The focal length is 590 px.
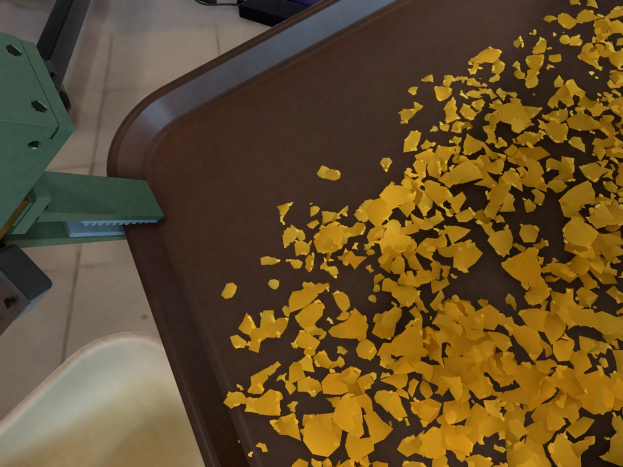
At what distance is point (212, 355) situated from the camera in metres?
0.280

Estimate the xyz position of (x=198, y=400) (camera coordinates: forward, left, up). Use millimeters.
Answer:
(259, 50, -74)

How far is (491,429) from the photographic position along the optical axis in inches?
9.41

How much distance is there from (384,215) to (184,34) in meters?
0.965

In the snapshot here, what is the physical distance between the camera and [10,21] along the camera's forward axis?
46.11 inches

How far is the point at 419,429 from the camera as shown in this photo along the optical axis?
247 mm

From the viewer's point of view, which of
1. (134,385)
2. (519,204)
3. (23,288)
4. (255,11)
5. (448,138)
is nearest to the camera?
(23,288)

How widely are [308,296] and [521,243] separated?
0.333ft

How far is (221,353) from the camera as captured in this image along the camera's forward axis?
281mm

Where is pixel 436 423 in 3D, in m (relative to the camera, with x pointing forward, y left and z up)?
(0.247, -0.052, -0.080)

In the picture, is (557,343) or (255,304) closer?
(557,343)

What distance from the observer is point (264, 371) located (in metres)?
0.270

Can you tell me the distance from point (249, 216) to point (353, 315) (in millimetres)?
79

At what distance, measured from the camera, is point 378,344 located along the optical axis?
10.46 inches

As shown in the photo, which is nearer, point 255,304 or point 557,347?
point 557,347

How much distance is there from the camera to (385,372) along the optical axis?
260 millimetres

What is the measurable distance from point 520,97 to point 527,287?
0.104m
